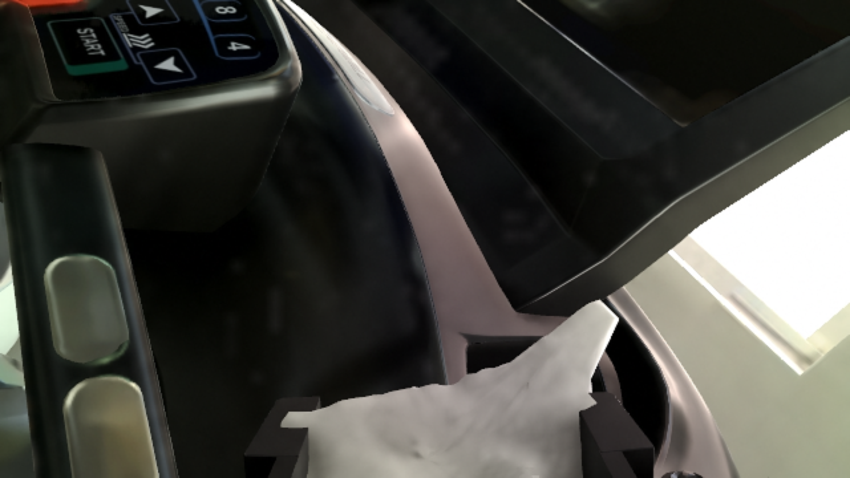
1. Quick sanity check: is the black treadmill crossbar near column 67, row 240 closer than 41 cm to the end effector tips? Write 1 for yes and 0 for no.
1
